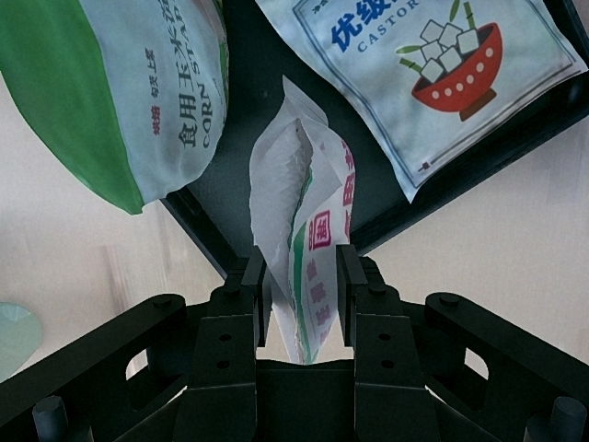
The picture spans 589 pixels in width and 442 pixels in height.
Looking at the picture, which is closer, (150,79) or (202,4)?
(150,79)

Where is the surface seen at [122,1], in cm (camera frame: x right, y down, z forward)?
(-6.1, -7.8, 14.5)

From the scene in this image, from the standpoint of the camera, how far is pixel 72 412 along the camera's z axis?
3.25 inches

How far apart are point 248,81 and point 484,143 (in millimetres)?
174

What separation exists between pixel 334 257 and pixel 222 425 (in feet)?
0.329

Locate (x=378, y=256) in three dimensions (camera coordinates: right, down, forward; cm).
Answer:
(6.8, 2.8, 32.8)

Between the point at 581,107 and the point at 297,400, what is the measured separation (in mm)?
280

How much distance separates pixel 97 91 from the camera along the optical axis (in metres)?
0.128

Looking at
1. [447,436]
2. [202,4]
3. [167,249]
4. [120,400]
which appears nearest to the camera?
[447,436]

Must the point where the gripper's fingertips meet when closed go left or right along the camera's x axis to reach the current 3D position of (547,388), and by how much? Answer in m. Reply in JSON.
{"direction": "right", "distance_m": 0.045}

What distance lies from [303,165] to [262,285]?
0.126 feet

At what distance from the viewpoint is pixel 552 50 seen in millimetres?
232

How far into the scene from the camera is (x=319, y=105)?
0.944ft

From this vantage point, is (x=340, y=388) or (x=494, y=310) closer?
(x=340, y=388)

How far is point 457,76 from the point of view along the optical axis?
235 mm

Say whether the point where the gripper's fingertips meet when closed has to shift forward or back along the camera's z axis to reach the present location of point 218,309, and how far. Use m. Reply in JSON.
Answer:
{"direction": "back", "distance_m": 0.048}

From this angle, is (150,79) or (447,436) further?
(150,79)

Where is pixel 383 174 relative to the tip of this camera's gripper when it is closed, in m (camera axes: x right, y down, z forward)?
(0.062, -0.055, 0.147)

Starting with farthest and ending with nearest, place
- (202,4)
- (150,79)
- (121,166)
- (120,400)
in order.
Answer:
(202,4)
(150,79)
(121,166)
(120,400)

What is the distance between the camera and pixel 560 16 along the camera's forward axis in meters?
0.247

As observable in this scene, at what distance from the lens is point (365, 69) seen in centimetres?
24.6

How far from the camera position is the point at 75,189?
31.0 cm

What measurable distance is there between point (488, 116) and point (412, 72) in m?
0.058

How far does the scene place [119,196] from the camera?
125mm

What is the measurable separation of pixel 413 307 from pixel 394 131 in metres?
0.160

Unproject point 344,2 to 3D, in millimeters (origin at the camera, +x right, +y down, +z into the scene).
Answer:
(29, -128, 239)

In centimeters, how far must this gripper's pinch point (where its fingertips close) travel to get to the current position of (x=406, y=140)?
13.7
